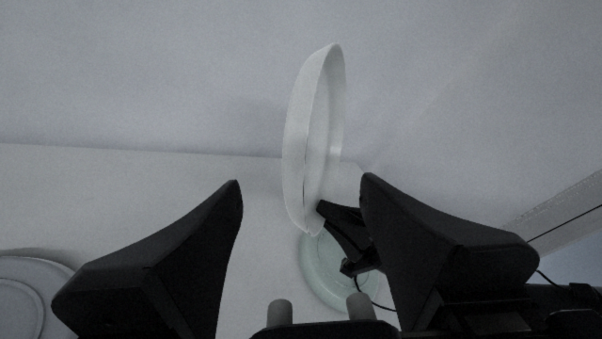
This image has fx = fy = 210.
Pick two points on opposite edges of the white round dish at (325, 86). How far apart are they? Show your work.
True size ≈ 13.6 cm
Edge pixels: (301, 229), (324, 47)
Size in the image = √((324 - 301)² + (229 - 47)²) = 183 px
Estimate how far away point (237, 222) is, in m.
0.11
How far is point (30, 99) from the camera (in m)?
0.30
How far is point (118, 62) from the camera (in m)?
0.31
